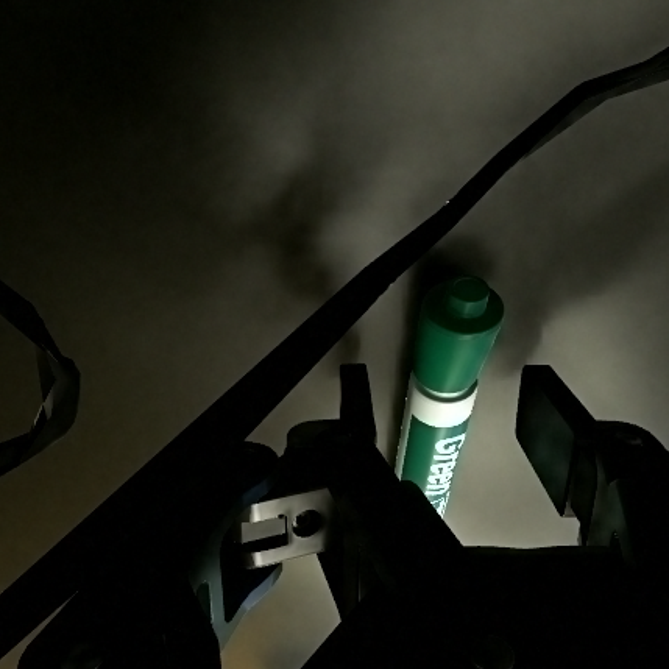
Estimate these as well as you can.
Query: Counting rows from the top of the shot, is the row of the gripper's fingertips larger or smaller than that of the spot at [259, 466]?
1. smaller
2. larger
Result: 1
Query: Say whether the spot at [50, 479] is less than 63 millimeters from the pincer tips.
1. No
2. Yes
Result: 1
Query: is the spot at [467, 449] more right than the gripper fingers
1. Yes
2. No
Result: 1
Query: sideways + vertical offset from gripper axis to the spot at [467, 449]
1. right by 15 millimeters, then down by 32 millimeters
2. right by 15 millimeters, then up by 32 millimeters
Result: 1
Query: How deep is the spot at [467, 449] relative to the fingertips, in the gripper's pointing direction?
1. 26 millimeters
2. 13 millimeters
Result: 1
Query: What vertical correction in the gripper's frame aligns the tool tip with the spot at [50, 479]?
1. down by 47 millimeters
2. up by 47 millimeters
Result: 1
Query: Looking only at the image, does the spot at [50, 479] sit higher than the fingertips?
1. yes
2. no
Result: 2
